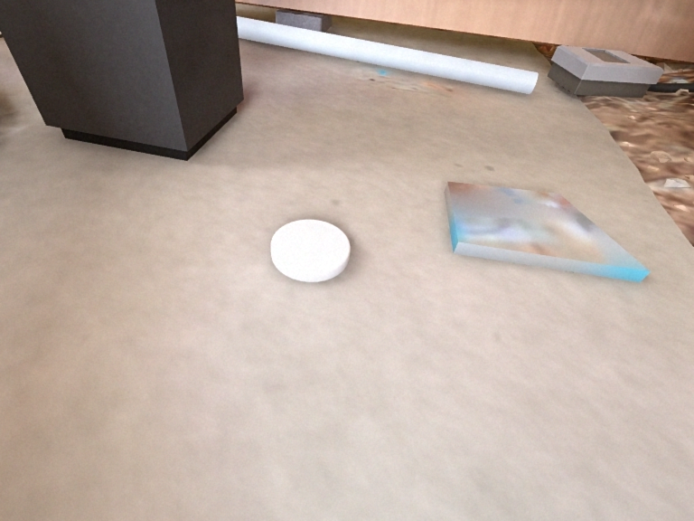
* **the white plastic pipe at (410, 61) depth (from camera) (meters):** 0.50
* **the flat rectangular slab at (535, 228) / the white cap at (293, 258) distance (meters):** 0.17
* **depth excess of the flat rectangular slab at (535, 228) over the white cap at (293, 258) (meters):** 0.05
